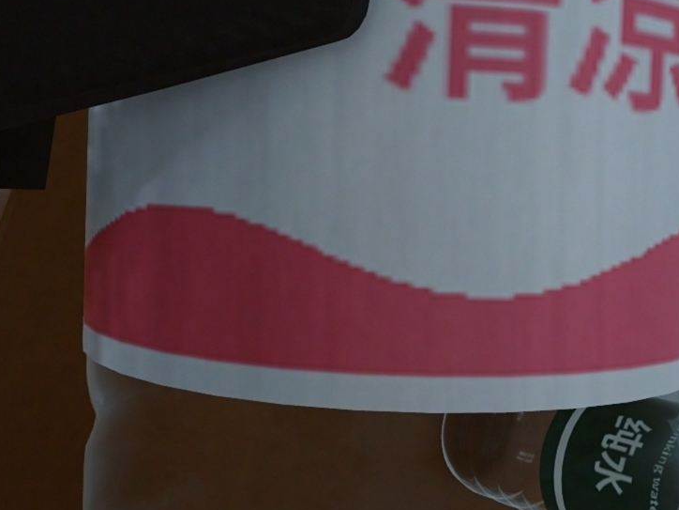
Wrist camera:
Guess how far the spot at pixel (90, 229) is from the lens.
3.4 inches
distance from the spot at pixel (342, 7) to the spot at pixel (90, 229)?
1.5 inches
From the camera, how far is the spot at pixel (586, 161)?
2.7 inches
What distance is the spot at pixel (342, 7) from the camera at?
2.4 inches
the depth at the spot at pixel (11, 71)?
2.7 inches
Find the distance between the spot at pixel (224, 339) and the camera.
2.8 inches
